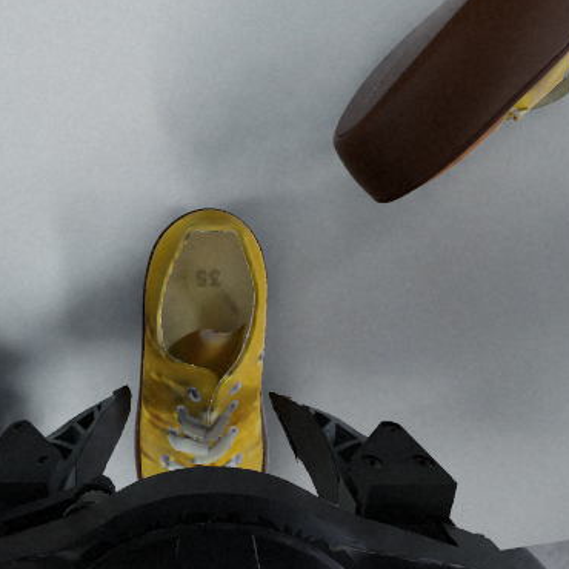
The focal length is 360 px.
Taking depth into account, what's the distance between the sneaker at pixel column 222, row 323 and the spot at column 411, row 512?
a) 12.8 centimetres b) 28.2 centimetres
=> a
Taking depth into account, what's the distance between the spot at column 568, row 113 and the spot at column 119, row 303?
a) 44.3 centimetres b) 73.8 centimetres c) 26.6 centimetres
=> c
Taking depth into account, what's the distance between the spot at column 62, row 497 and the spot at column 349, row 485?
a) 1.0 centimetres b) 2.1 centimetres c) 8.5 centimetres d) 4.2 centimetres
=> c
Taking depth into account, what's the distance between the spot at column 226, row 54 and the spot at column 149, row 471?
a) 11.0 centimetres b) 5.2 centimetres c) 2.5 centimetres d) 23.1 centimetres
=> d
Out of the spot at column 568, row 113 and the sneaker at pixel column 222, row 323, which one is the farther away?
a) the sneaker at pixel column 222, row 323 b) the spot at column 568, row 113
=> b
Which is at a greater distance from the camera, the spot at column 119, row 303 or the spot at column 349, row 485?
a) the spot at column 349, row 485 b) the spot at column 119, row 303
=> b
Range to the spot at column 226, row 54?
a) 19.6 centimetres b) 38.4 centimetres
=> a
